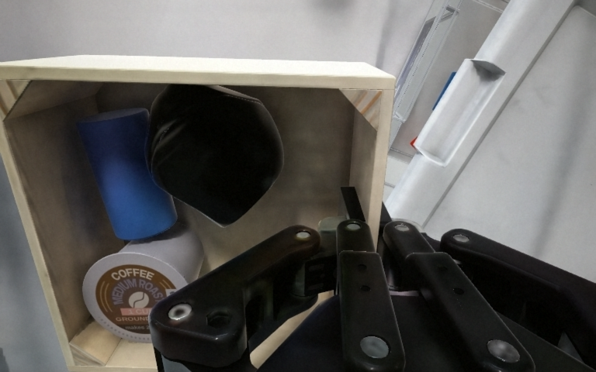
distance camera to the point at column 295, row 12 ... 0.296 m
the point at column 566, row 301 camera range ... 0.093 m
camera proximity the point at column 409, row 257 vs the point at column 249, row 43 ... the point at column 409, row 257
distance between the point at column 572, row 319 and the point at column 249, row 43 ... 0.287 m
distance camera to the point at column 572, row 319 ... 0.090 m
estimated depth of the point at column 7, row 21 ... 0.298 m
camera depth of the point at column 213, row 172 ... 0.133 m
Distance (the point at column 295, row 12, the point at column 409, row 257) ... 0.256 m
